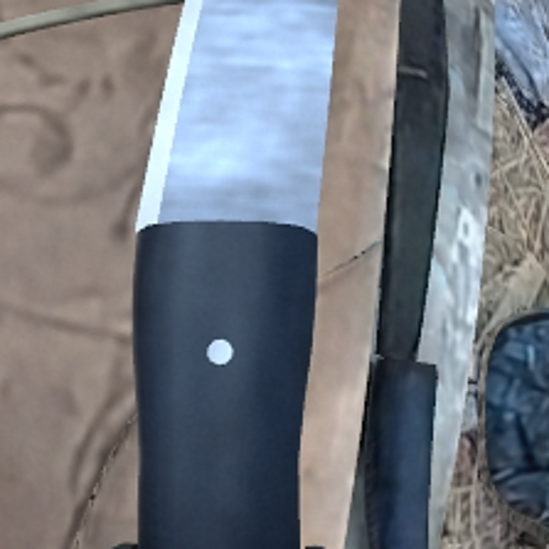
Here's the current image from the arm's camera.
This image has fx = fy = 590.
> the surface at (296, 493) further from lens than the surface at (119, 377)
Write 1 for yes and 0 for no.
0
> From this vantage point, how far off is the surface at (427, 323)? No need to be exact. Say it as you would aloud.
Twenty-six centimetres
> Along the camera's viewing axis, how much farther is the surface at (45, 279) than the surface at (163, 395)? No need to be exact. Say it as you would aloud.
Nine centimetres
> how far the surface at (45, 279) from the surface at (237, 249)
No need to be exact. Say it as you would aloud.
Eleven centimetres
> How far does the camera sit from the surface at (168, 244)? No need to be exact. Say it as you would aloud.
Eight centimetres
> From the viewpoint of this shot, is the surface at (237, 249) under 20 centimetres away? Write 1 for yes and 0 for no.
1
